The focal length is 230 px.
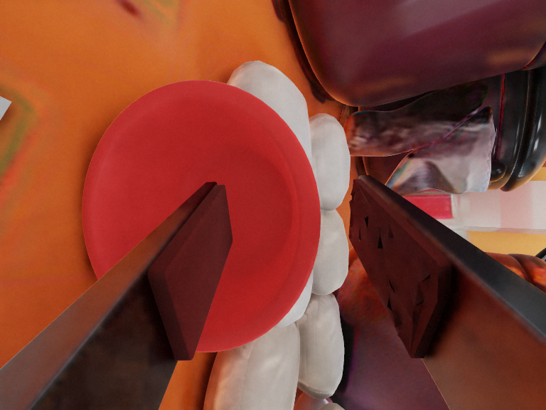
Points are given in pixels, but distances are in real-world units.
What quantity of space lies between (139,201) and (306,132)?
0.333 feet

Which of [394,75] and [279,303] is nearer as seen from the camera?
[279,303]

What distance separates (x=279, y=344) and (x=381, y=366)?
0.363ft

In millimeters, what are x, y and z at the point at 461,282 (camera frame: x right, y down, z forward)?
(26, 11, 32)

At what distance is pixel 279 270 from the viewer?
3.49 inches

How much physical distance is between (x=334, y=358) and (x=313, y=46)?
259 millimetres

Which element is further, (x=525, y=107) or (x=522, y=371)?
(x=525, y=107)

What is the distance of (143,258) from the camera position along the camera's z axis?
38 millimetres

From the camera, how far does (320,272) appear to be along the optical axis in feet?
0.605

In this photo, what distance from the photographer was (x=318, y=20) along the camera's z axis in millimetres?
186

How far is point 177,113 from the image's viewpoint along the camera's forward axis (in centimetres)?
8.6

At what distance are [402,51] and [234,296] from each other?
8.75 inches

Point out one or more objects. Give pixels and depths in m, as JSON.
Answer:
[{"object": "crumpled packet", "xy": [439, 132], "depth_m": 0.268}]

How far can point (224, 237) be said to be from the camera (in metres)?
0.071

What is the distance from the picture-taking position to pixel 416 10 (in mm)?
164

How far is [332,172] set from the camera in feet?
0.618

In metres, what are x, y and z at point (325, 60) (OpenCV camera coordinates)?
(0.047, -0.130, 0.211)

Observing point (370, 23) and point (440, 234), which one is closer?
point (440, 234)
